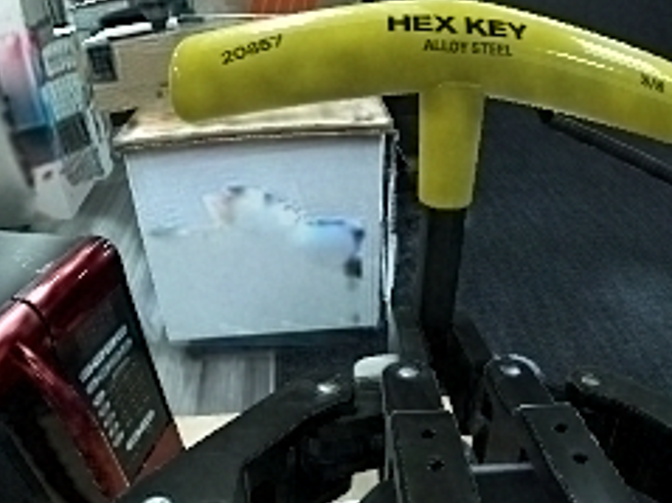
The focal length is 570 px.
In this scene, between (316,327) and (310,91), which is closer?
(310,91)

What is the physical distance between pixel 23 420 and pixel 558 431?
1.246 ft

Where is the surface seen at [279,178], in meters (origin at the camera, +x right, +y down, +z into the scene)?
(-0.160, -0.210, 1.615)

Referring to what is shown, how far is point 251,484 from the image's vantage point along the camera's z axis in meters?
0.093

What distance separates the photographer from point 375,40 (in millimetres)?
114

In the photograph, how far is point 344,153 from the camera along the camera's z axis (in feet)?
5.164

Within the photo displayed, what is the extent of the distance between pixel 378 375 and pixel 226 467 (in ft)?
0.169

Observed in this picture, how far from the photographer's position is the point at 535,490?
86 mm

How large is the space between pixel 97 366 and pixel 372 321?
148.9 centimetres

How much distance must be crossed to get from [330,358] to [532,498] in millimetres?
1955

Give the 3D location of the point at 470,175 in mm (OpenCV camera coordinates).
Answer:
(32, -19, 133)

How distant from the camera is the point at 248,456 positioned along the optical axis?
3.64 inches

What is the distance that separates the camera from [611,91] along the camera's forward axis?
0.117 meters

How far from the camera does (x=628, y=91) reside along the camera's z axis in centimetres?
11.7

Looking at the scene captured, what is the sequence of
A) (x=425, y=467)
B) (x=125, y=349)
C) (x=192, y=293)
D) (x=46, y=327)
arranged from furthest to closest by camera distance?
1. (x=192, y=293)
2. (x=125, y=349)
3. (x=46, y=327)
4. (x=425, y=467)

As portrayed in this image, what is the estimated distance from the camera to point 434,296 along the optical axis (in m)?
0.148

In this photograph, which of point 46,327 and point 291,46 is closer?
point 291,46

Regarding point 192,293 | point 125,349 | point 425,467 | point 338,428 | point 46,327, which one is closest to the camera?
point 425,467

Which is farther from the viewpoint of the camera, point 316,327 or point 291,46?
point 316,327

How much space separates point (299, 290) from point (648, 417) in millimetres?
1727

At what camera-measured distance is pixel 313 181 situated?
5.313ft

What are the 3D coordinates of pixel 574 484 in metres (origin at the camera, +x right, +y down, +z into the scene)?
(0.037, 0.035, 0.077)

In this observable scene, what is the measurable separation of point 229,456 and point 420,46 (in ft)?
0.292
